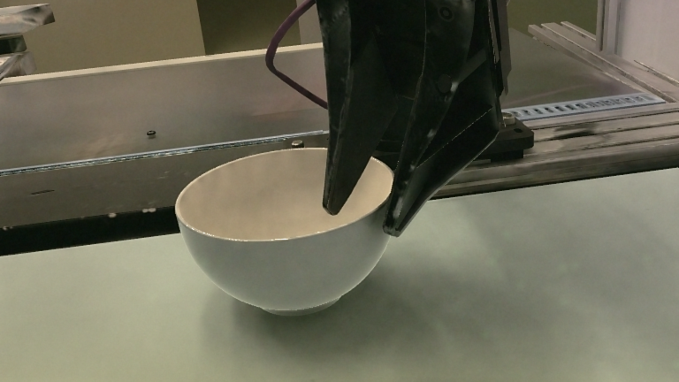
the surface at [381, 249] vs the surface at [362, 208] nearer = the surface at [381, 249]
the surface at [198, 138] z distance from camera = 66.2cm
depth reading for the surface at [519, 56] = 84.8cm
